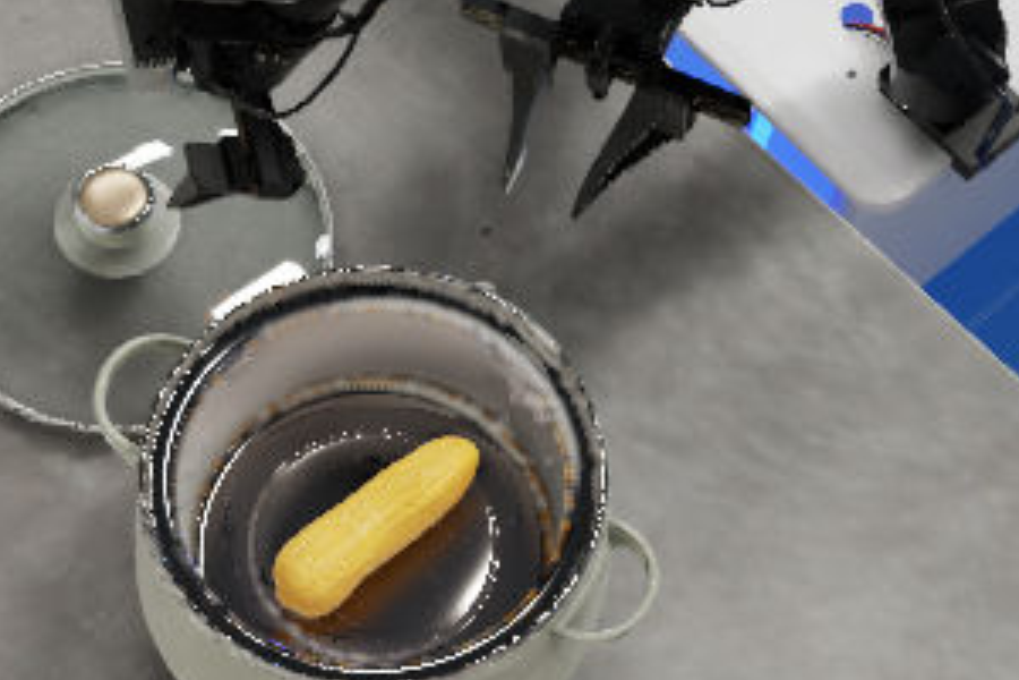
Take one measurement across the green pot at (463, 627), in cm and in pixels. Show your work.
Physical size ≈ 25.0 cm
Edge pixels: (143, 609), (604, 433)
Size in the image = √((604 − 143)² + (609 − 433)²) = 493 px
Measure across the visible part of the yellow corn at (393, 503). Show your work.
Physical size ≈ 13.3 cm
Edge pixels: (280, 601), (468, 440)
Size in the image = √((468 − 280)² + (601 − 440)²) = 248 px
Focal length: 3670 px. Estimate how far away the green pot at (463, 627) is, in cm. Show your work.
Depth = focal length × physical size ÷ size in the image = 3670 × 25.0 ÷ 493 = 186.1 cm
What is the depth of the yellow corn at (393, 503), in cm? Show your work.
Depth = focal length × physical size ÷ size in the image = 3670 × 13.3 ÷ 248 = 196.8 cm
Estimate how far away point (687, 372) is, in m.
2.02
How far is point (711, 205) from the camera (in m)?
2.07
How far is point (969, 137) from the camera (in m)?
2.07
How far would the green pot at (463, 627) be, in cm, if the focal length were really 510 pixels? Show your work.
Depth = focal length × physical size ÷ size in the image = 510 × 25.0 ÷ 493 = 25.9 cm
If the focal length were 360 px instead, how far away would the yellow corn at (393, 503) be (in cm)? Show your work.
Depth = focal length × physical size ÷ size in the image = 360 × 13.3 ÷ 248 = 19.3 cm
